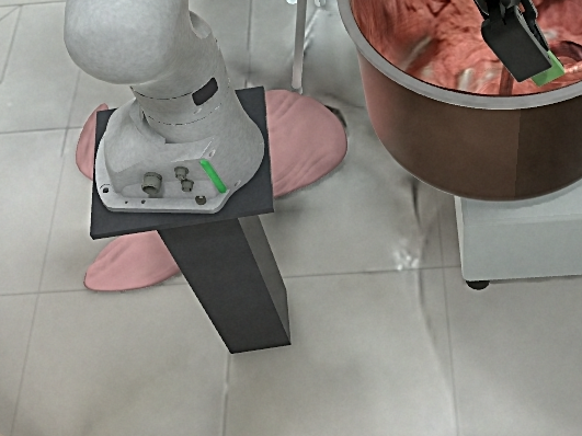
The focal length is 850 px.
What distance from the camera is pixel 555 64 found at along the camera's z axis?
24.33 inches

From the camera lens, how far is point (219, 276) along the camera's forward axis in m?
1.33

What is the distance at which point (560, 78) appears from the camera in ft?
4.09

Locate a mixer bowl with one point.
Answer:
(551, 156)

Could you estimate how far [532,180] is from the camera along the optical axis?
1217 millimetres

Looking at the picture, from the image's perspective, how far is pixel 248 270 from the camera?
4.317 ft

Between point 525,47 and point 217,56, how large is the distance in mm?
465

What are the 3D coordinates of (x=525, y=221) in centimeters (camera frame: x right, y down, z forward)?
(37.9, 0.6, 133.8)

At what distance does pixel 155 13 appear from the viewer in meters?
0.77

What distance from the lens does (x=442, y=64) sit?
1429 millimetres

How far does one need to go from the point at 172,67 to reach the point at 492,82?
72.1 cm

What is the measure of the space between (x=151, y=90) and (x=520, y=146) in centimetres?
51.5

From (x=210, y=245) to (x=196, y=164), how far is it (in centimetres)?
22.7

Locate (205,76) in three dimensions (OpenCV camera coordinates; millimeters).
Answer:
(-93, -158, 938)

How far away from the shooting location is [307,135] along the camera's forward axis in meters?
1.81
